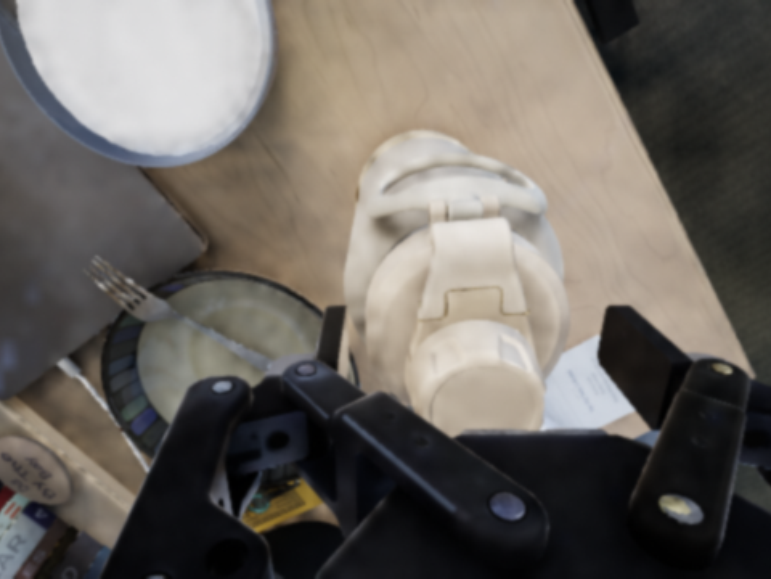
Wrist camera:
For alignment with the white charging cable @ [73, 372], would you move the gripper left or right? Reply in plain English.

For alignment with the white charging cable @ [73, 372], the direction of travel is left.

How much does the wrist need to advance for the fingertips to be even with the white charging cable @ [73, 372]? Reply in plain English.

Measured along the approach axis, the fingertips are short of the white charging cable @ [73, 372] by 212 mm.

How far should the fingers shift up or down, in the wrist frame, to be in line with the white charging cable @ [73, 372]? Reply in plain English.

Looking through the wrist camera, the vertical separation between the gripper's forward line and the white charging cable @ [73, 372] is 158 mm down.

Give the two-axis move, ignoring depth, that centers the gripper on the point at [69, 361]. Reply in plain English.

To center the point at [69, 361] on the tool axis, the gripper moves 304 mm to the left and 149 mm down.

